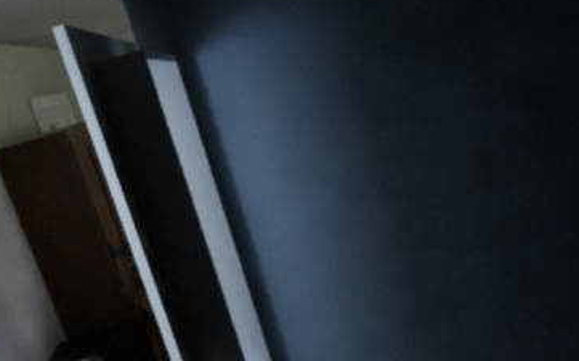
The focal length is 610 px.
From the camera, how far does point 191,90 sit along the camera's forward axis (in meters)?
2.04

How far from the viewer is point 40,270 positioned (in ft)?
11.37

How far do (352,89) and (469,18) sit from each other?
0.47 metres

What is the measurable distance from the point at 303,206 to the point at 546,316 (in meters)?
1.07

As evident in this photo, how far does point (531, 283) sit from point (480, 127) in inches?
25.68

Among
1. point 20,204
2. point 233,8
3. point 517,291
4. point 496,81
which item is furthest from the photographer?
point 20,204

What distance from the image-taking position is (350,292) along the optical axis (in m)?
2.23

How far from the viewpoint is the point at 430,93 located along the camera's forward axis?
2.13m

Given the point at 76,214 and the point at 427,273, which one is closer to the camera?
the point at 427,273

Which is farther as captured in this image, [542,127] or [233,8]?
[542,127]

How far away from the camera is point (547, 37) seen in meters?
2.13

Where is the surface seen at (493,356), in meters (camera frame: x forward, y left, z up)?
(2.344, -0.803, -0.695)

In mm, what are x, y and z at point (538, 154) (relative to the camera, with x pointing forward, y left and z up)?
(2209, -919, 95)

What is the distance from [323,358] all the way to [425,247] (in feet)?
1.87

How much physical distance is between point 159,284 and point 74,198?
93.67 inches

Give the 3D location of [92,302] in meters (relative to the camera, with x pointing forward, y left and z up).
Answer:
(3.530, 1.137, -0.705)

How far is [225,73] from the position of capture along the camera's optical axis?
6.711ft

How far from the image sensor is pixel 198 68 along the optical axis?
2.03 metres

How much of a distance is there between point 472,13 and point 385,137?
0.52 metres

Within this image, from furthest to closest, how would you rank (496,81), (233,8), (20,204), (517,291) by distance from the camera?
(20,204)
(517,291)
(496,81)
(233,8)

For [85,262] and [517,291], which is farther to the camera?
[85,262]

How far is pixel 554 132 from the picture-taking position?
219.9 cm

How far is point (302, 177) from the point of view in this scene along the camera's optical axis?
213.6 cm
